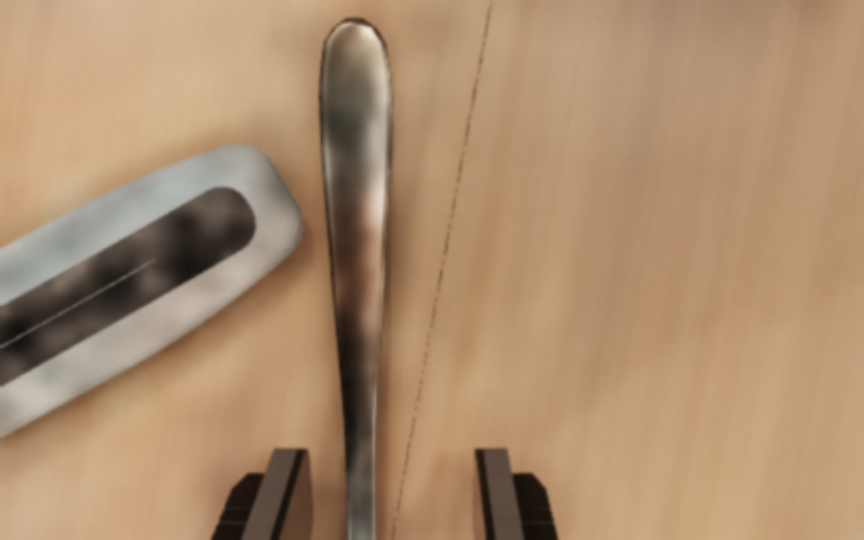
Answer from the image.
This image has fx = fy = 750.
the thin utensil located at (346, 142) horizontal side vs hand: left
the spot at pixel (841, 264) lateral offset from the fingertips: 106mm right
gap fingertips the spot at pixel (210, 238): 68mm
wrist-cam vertical offset from the gripper's centerline to the thin utensil located at (346, 142): 66mm up
